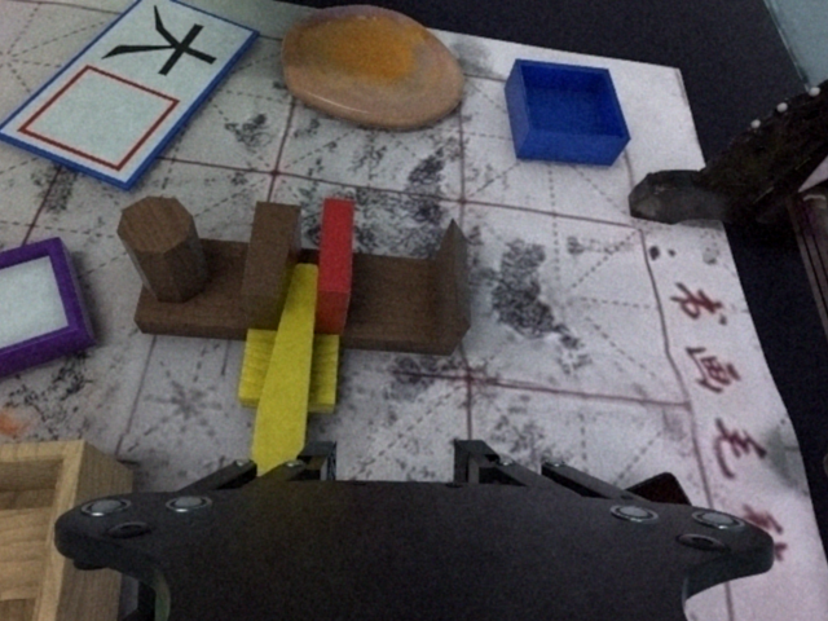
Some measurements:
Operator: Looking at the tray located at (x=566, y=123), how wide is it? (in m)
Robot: 0.065 m.
